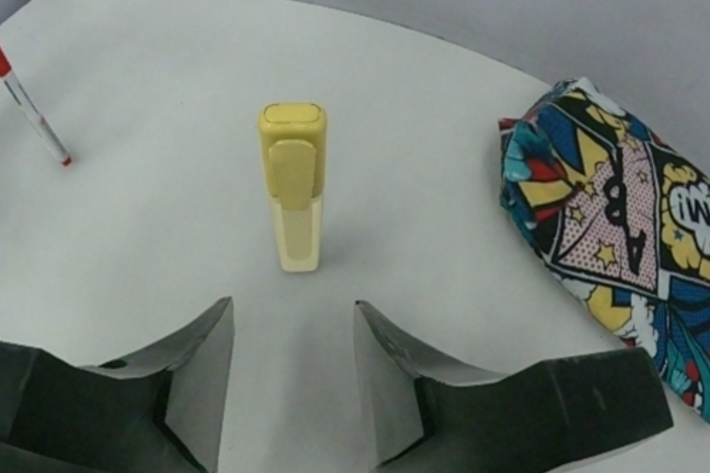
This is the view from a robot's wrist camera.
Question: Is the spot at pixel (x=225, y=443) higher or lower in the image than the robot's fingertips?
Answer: lower

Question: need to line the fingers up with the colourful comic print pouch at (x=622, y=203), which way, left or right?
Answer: right

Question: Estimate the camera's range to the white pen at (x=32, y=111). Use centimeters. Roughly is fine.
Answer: 20 cm

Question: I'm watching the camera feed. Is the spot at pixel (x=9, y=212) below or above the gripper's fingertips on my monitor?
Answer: above

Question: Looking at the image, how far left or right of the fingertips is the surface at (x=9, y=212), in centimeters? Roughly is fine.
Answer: left by 24 cm

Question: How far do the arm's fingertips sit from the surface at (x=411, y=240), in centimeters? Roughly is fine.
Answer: 12 cm

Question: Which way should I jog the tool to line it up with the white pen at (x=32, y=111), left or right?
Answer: left

